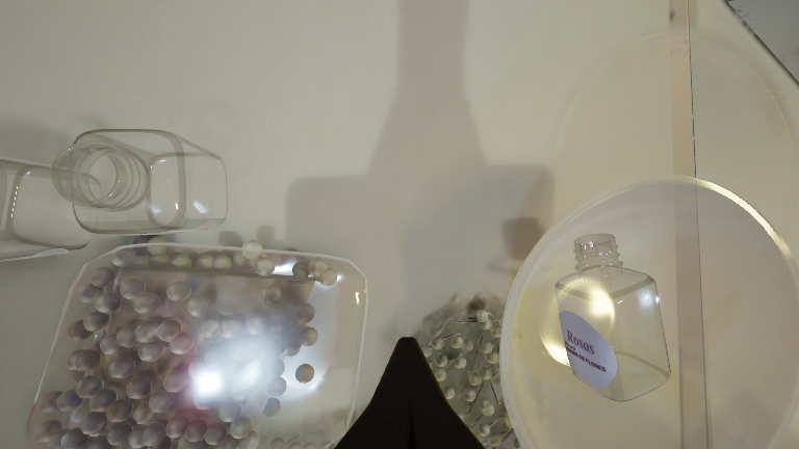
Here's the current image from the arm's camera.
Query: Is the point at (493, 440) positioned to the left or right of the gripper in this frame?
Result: Right
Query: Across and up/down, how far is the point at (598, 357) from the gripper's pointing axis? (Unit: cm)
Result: 7.0 cm to the right; 2.4 cm down
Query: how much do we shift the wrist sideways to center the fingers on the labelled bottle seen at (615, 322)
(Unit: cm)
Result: 7.3 cm to the right
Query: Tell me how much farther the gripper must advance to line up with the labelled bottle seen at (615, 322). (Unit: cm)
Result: 2.5 cm
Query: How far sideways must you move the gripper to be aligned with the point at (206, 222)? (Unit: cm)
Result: 6.5 cm to the left
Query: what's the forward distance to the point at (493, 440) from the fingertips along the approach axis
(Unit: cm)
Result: 2.2 cm
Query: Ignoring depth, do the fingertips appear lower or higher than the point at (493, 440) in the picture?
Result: Higher
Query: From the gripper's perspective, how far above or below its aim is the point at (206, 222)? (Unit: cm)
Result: 2.7 cm up
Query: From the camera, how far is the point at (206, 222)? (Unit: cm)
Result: 12.3 cm
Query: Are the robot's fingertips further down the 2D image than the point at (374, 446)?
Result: No
